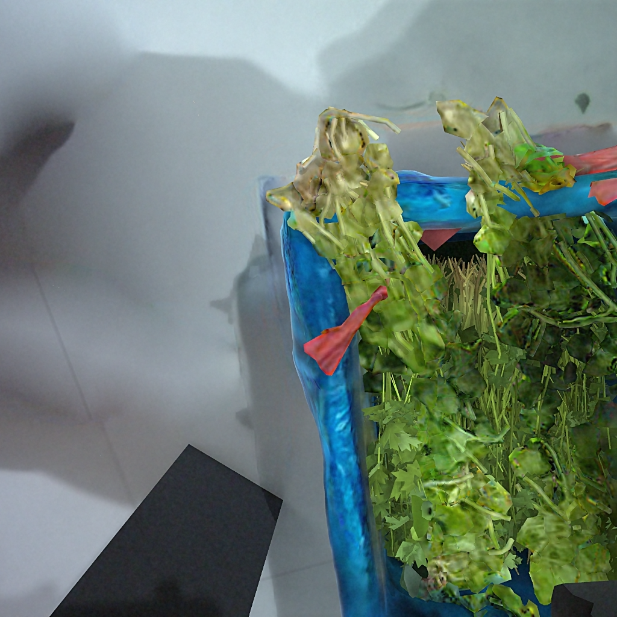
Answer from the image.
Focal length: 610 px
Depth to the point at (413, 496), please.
Looks like 53.8 cm.

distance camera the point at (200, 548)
Roughly 59.7 cm.

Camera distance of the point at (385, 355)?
It's roughly 55.8 cm from the lens.

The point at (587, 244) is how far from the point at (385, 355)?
That's roughly 19.7 cm.

